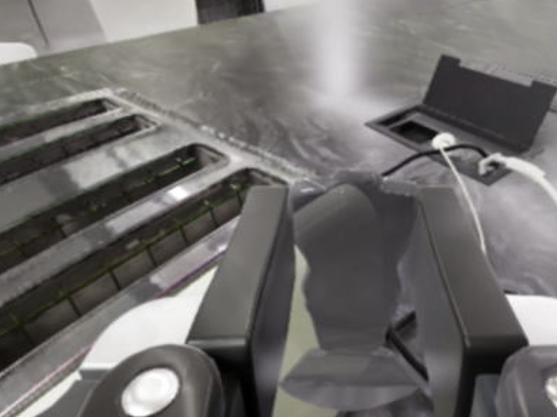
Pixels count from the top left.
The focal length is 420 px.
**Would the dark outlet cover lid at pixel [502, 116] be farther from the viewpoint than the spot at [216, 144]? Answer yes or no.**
Yes.

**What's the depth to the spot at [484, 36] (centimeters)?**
Depth: 93 centimeters.

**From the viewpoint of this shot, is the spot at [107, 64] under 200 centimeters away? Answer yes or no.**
Yes.

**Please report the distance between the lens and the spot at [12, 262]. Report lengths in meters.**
The spot at [12, 262] sits about 0.23 meters away.

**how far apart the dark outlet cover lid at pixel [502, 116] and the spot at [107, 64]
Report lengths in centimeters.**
Approximately 83 centimeters.

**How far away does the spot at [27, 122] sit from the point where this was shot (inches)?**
About 13 inches from the camera.

